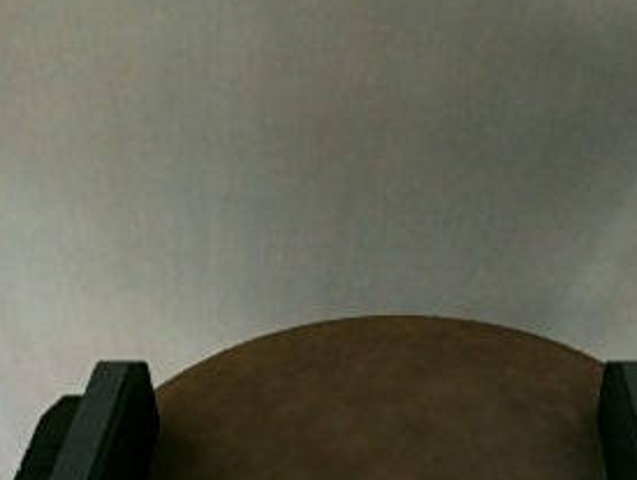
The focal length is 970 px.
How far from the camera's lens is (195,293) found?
0.294m

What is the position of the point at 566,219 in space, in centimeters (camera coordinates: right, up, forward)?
(6.6, 0.6, 25.6)

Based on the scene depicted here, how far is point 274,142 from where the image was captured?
0.236 metres

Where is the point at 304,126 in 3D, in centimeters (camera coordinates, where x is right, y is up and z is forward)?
(-0.3, 2.7, 23.1)

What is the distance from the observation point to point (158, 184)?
0.252 meters

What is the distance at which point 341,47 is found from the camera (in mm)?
210

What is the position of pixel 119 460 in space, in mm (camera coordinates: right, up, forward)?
(-28, -31, 140)

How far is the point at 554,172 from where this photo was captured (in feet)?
0.788

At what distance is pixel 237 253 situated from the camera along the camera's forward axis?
0.904 feet

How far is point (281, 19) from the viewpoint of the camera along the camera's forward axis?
0.672ft

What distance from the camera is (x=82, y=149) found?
24.2 cm

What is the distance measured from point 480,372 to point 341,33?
0.277 feet

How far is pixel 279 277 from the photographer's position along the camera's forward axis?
0.933 ft
